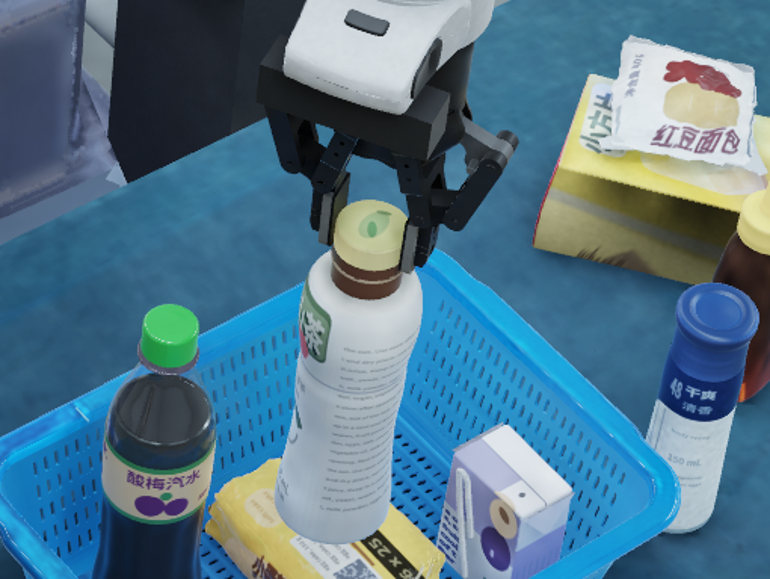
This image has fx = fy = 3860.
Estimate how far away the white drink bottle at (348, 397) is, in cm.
207.6
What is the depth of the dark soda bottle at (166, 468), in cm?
216.0
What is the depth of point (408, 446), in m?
2.38
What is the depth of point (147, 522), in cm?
217.2
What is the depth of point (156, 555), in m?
2.20
